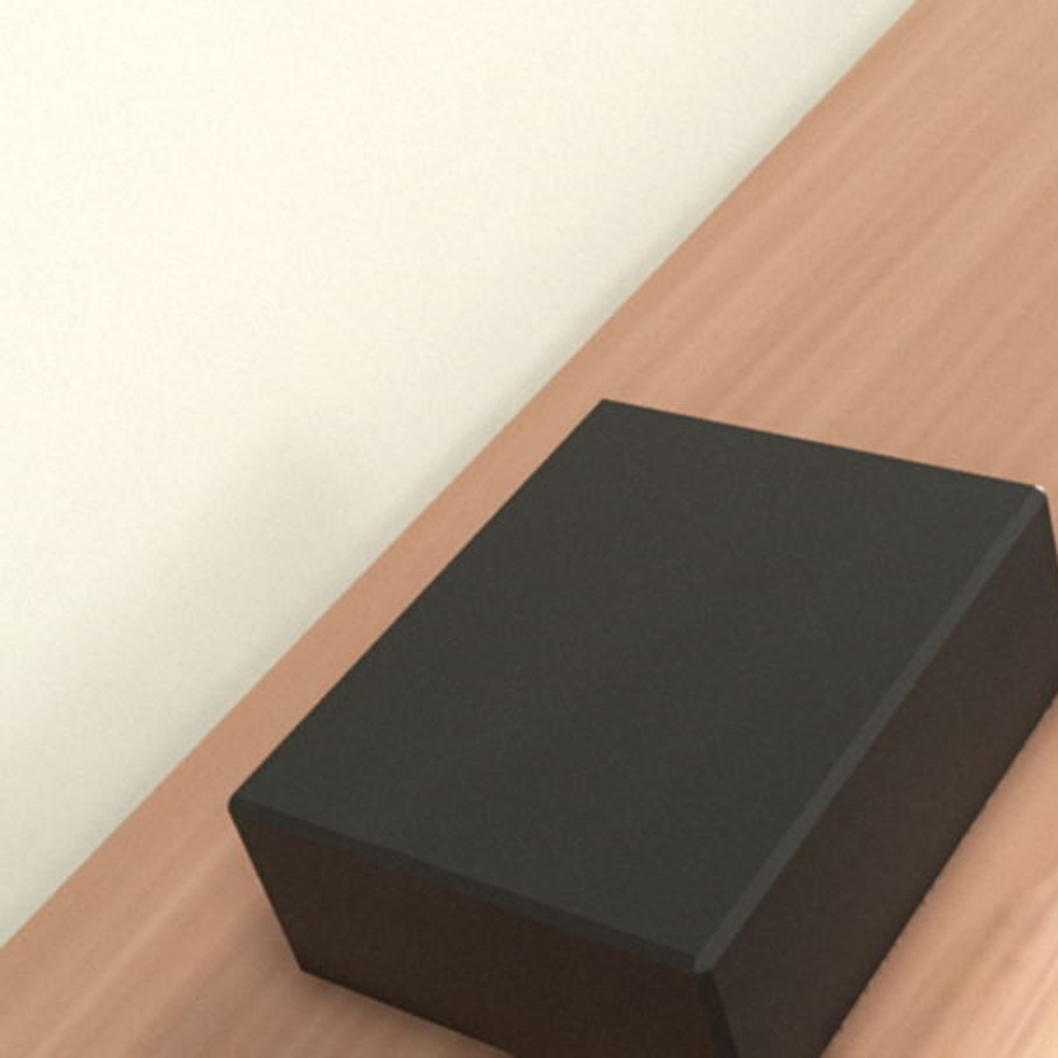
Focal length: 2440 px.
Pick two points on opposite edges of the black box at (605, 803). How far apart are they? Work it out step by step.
Actual size ≈ 12.6 cm
Endpoints: (457, 1031), (839, 446)
Apparent size = √((839 - 457)² + (1031 - 446)²) = 699 px
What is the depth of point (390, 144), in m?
0.536
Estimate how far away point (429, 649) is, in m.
0.437
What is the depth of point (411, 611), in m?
0.447
